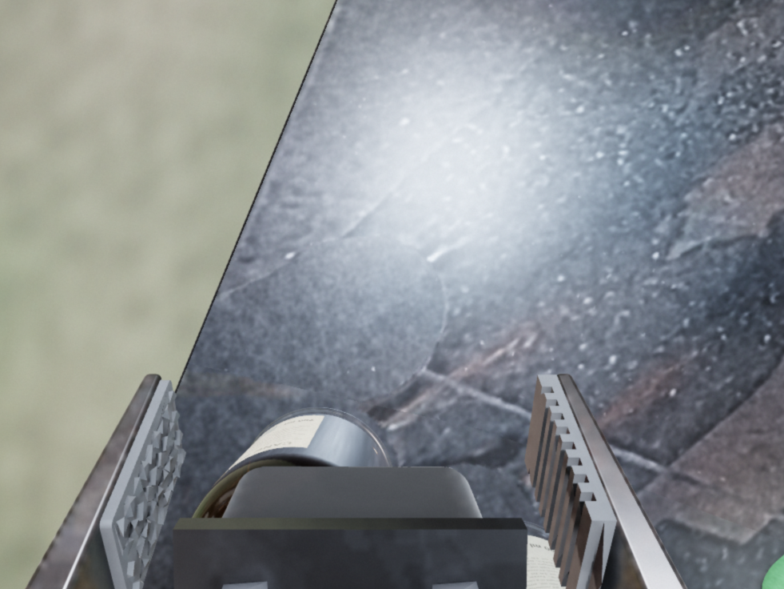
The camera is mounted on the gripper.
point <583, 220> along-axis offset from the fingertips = 28.1 cm
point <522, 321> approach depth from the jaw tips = 24.8 cm
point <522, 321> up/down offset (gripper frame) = Down by 13.4 cm
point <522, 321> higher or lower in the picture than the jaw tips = Higher
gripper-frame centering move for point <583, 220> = Right by 14.2 cm, then down by 7.9 cm
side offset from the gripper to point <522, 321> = Right by 10.2 cm
